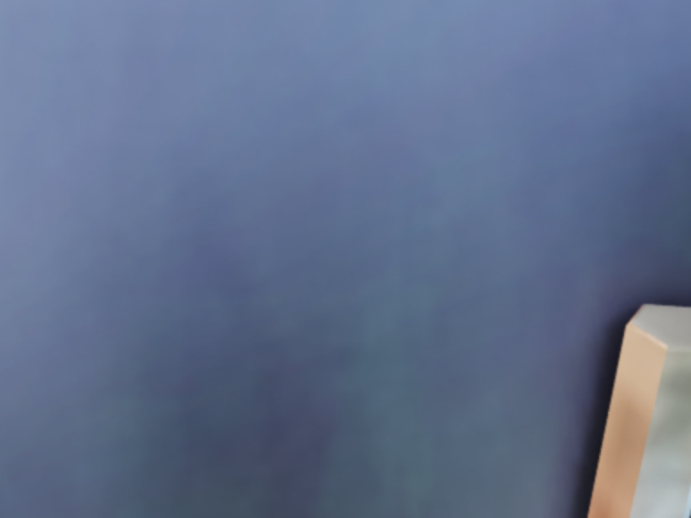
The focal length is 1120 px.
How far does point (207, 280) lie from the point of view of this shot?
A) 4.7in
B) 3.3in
B) 3.3in
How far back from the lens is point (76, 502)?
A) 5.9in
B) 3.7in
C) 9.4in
B) 3.7in
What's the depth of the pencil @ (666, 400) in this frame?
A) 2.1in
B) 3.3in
B) 3.3in
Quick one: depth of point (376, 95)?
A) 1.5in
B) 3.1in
B) 3.1in
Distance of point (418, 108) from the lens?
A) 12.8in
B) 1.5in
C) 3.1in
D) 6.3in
C) 3.1in
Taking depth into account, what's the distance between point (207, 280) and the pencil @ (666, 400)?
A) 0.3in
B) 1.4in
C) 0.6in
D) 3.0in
B) 1.4in
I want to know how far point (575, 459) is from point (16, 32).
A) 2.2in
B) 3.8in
A) 2.2in
